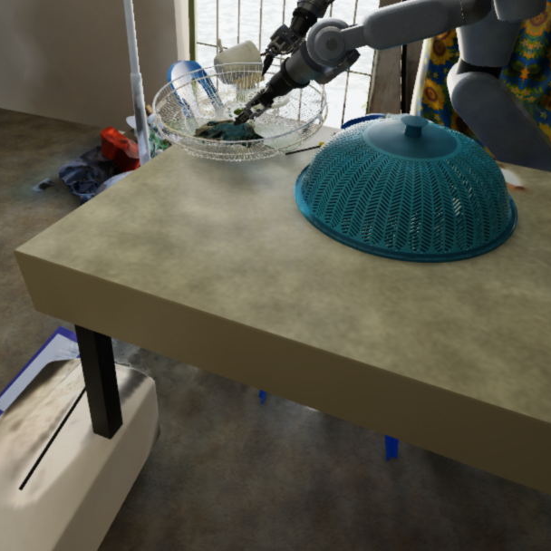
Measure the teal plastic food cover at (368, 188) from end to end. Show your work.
Actual span ≈ 43.3 cm
Opposite edges: (294, 188), (507, 188)
Apparent span = 507 − 294 = 213 px
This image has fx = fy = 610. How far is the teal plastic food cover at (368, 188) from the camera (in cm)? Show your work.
Depth = focal length × actual span / apparent span = 610 × 43.3 / 213 = 124.0 cm
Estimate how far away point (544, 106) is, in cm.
210.1
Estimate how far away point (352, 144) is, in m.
1.249
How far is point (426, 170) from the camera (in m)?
1.160
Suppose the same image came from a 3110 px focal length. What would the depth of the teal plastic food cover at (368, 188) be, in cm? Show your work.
Depth = focal length × actual span / apparent span = 3110 × 43.3 / 213 = 632.2 cm
